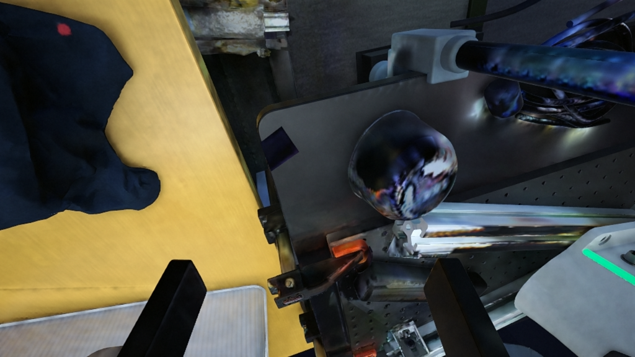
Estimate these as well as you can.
Query: Find the left/right offset of the spot at pixel (51, 173) relative to the tips of the gripper.
Result: Approximately 8.1 in to the left.
Query: Which is the shorter reach from the fingertips, the spot at pixel (161, 248) or the spot at pixel (513, 243)?
Result: Closest is the spot at pixel (513, 243).
Query: How far away from the viewer does the spot at pixel (51, 173) sit?
Result: Around 7.6 in.
